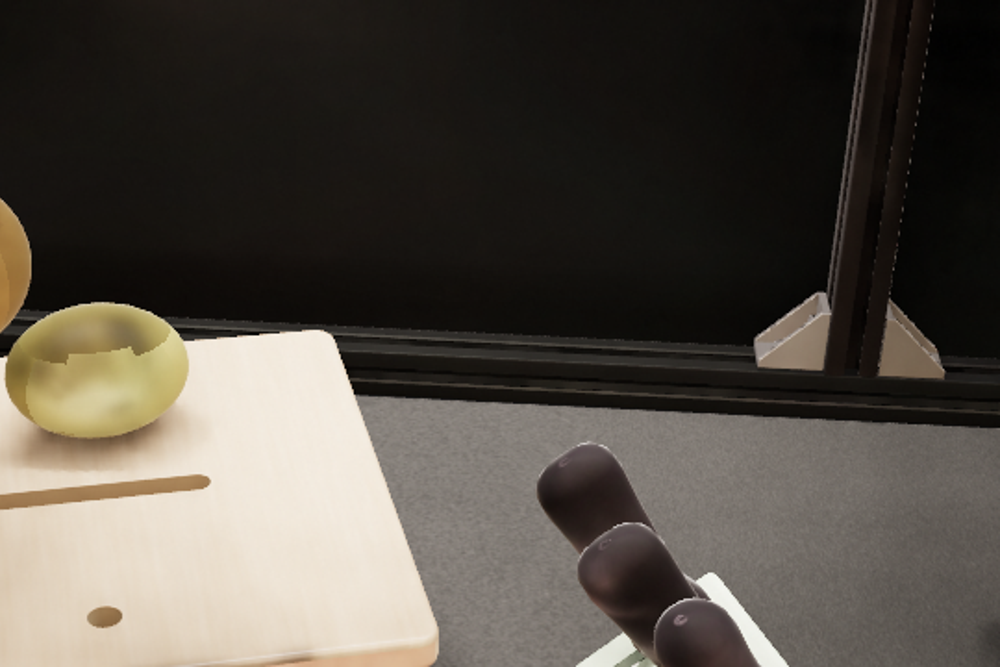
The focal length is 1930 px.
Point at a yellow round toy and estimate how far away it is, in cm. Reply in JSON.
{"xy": [125, 384], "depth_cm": 50.1}
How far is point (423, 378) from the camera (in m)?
0.754
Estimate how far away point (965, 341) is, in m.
0.756
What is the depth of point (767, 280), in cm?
74.4
